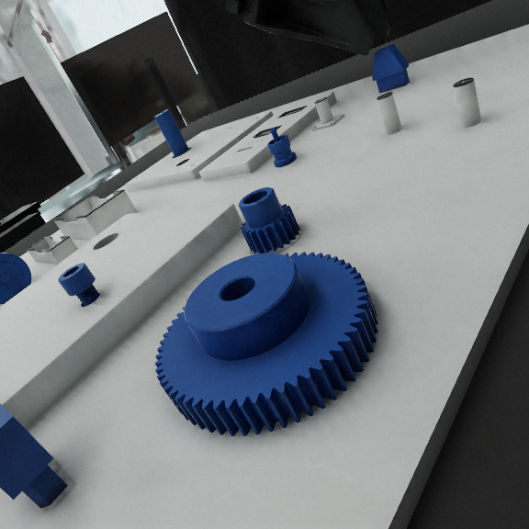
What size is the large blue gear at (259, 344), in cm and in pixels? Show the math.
Real size ~ 5.8 cm
Opposite edges: (165, 392), (368, 290)
Size in the image = sqrt((368 - 165)**2 + (392 - 290)**2) = 227 px
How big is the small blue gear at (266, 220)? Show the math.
Real size ~ 2.6 cm
Opposite edges: (253, 192), (279, 247)
Size in the image = sqrt((279 - 253)**2 + (247 - 192)**2) = 61 px
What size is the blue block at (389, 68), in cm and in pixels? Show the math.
Real size ~ 2.7 cm
Opposite edges: (382, 47), (395, 87)
Size in the image = sqrt((395 - 382)**2 + (87 - 47)**2) = 42 px
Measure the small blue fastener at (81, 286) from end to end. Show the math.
Real size ~ 1.7 cm
Opposite edges: (68, 268), (93, 301)
Size in the image = sqrt((93 - 68)**2 + (301 - 268)**2) = 41 px
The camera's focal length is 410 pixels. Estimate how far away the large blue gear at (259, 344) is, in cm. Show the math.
Depth = focal length * real size / size in the image = 410 * 5.8 / 227 = 10.5 cm
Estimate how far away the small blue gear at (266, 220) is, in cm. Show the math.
Depth = focal length * real size / size in the image = 410 * 2.6 / 61 = 17.5 cm
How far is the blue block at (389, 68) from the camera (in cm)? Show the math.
Depth = focal length * real size / size in the image = 410 * 2.7 / 42 = 26.4 cm
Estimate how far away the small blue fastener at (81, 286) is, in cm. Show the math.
Depth = focal length * real size / size in the image = 410 * 1.7 / 41 = 17.0 cm
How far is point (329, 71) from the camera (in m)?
0.50
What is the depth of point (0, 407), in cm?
10.4
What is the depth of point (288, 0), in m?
0.28
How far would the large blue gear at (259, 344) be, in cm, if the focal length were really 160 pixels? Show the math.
Depth = focal length * real size / size in the image = 160 * 5.8 / 227 = 4.1 cm
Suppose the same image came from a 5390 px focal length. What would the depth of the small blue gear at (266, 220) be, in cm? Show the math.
Depth = focal length * real size / size in the image = 5390 * 2.6 / 61 = 229.7 cm
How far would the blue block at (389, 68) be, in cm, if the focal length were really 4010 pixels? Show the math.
Depth = focal length * real size / size in the image = 4010 * 2.7 / 42 = 257.8 cm
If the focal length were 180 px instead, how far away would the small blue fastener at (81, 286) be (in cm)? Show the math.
Depth = focal length * real size / size in the image = 180 * 1.7 / 41 = 7.5 cm
